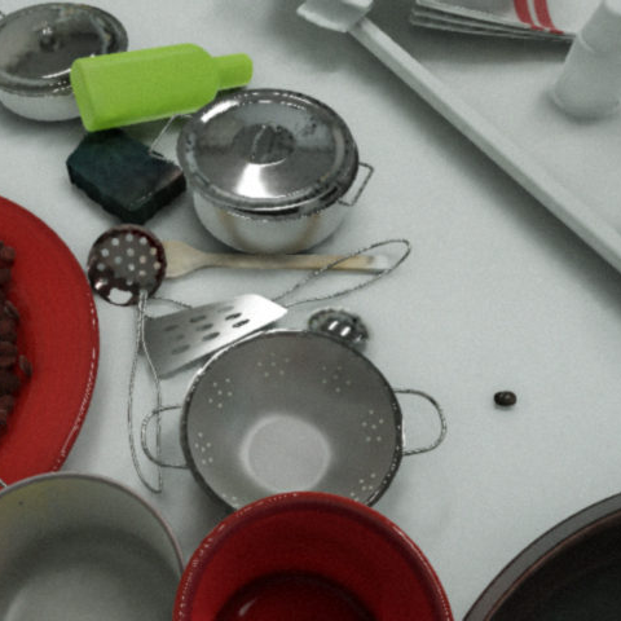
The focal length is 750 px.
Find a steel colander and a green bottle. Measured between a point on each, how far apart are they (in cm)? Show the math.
Steel colander: at (291, 378), depth ≈ 36.4 cm
Green bottle: at (157, 88), depth ≈ 46.6 cm
Difference in the image plane ≈ 18.5 cm
Depth difference = 46.6 − 36.4 = 10.2 cm
Total distance = √(difference in the image plane² + depth difference²) = √(18.5² + 10.2²) = 21.1 cm
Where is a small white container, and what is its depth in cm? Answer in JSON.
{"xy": [594, 49], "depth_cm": 44.3}
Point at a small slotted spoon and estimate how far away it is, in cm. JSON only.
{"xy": [92, 272], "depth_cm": 42.1}
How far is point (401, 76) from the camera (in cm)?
50.3
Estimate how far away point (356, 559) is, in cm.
29.1
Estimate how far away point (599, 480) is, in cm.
34.7
